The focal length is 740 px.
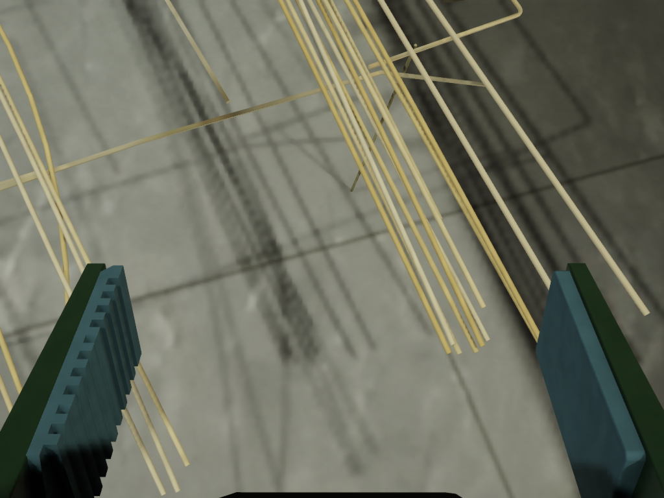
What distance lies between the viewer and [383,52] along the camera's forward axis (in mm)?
421

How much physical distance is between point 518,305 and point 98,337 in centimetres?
28.8

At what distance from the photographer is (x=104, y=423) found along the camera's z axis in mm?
134

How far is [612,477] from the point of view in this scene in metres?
0.116

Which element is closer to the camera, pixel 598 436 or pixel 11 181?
pixel 598 436

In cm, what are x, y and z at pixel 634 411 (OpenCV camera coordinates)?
(4.7, 2.5, 11.6)

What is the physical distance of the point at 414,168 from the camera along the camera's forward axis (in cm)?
40.1

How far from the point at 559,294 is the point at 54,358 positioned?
0.093 m

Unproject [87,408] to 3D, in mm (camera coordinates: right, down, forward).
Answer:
(-41, 27, 126)

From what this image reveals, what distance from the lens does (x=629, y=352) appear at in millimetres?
127

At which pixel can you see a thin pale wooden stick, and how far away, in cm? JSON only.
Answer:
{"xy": [385, 8], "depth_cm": 43.9}

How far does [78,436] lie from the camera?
0.122 meters

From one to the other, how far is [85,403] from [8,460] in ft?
0.057

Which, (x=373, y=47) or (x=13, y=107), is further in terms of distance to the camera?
(x=373, y=47)

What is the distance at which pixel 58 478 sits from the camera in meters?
0.116

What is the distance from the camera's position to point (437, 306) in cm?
37.7

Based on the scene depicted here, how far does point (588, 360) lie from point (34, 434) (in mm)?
91

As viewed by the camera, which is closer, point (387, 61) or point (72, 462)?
point (72, 462)
